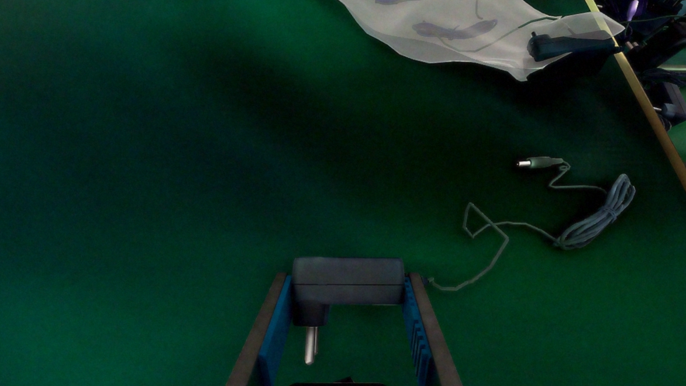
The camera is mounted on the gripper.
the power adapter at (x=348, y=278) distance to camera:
136 millimetres
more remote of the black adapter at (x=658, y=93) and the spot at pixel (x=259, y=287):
the black adapter at (x=658, y=93)
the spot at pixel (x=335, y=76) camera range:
276 millimetres
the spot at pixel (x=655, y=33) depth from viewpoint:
379 millimetres
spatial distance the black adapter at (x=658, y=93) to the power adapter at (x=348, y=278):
531 millimetres
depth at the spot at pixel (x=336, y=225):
212 millimetres
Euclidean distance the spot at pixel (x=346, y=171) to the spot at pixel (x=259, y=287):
118 millimetres
